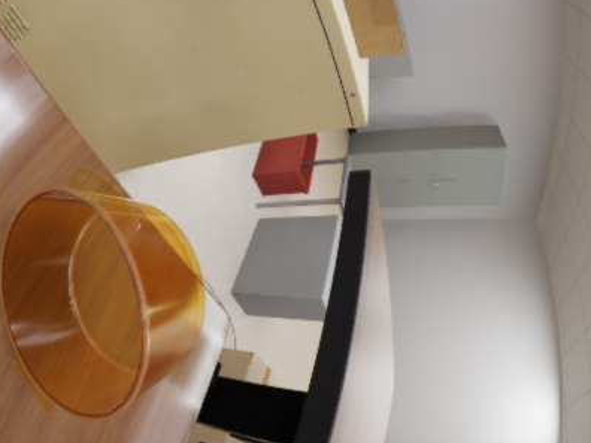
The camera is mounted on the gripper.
A straight line from the spot at pixel column 160, row 96 to the transparent cup @ column 76, row 312 would be 0.553 m long.
A straight line from the spot at pixel column 224, row 296 to the spot at pixel column 346, row 173 would be 0.830 m long.
A straight line from the spot at pixel column 270, row 220 to the spot at pixel column 269, row 360 would be 0.793 m long.
